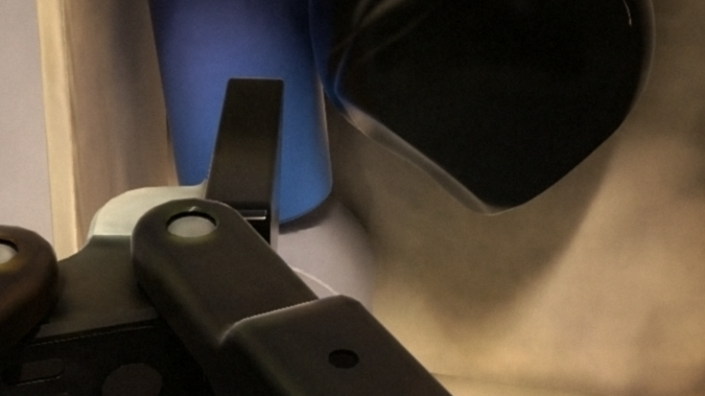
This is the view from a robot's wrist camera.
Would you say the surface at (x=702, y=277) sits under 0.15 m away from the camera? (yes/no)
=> No
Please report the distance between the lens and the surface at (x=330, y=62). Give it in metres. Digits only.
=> 0.200
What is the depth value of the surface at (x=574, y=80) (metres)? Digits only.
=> 0.193
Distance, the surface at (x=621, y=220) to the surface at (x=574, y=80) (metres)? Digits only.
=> 0.066
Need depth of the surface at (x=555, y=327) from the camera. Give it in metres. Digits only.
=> 0.265
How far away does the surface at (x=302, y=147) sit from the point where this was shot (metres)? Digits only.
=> 0.226
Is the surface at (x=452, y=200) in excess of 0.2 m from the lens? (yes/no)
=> Yes
